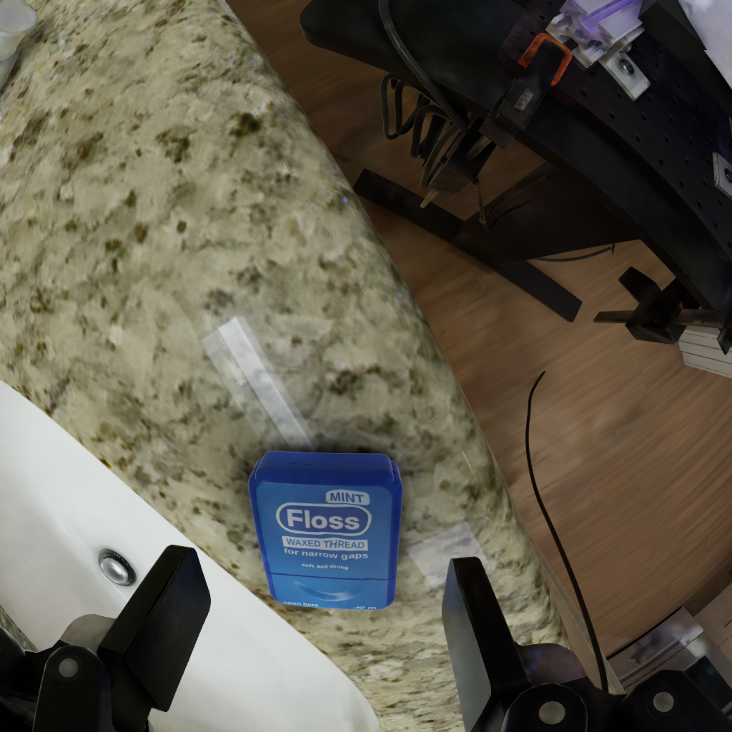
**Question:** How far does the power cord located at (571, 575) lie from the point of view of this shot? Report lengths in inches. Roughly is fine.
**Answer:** 16 inches

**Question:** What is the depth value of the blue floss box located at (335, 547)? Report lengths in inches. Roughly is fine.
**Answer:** 3 inches

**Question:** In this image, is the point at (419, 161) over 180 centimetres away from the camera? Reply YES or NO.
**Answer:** NO

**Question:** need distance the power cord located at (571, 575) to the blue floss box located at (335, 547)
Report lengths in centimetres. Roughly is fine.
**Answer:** 52 centimetres

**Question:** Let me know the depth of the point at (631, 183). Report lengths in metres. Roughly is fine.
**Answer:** 0.19 metres

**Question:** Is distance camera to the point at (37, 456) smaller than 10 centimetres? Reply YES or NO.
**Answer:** NO

